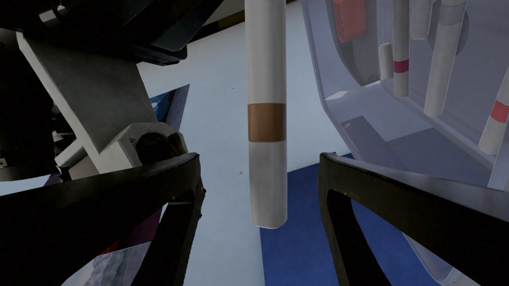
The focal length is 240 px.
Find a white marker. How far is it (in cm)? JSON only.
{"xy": [264, 155], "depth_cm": 7.7}
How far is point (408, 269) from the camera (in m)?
0.229
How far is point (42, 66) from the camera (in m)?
0.094
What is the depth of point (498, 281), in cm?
2.3
